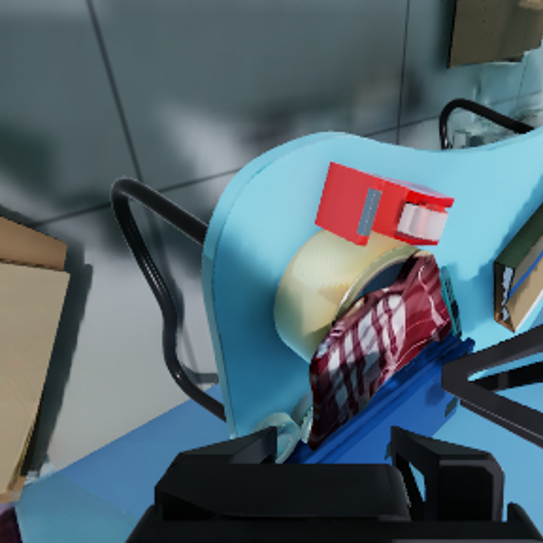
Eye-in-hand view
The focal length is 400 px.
How far are you from the brown cardboard packaging seen at (542, 232)? Measure from the fingertips. In inches, please. A rough figure will do. Spell it out.

fifteen inches

Tell me the gap between the fingertips and the red tape dispenser. In inches, please. A rough figure will do. Spell it out.

five inches

In this image, how far are the gripper's fingertips from point (76, 189), in inches? A rough figure will do. Spell it out.

thirteen inches

From the hand camera, give point (364, 329)'s vertical offset from the gripper centerline. In inches, please. A rough figure will do. Spell it out.

up by two inches

Along the gripper's pointing direction, would point (364, 329) lie beyond a 2 inches advance? Answer yes or no.

no

Under 3 inches from my fingertips to the red checked cloth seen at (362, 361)? Answer yes or no.

yes

In image terms, is point (364, 329) left of the end effector? Answer yes or no.

no

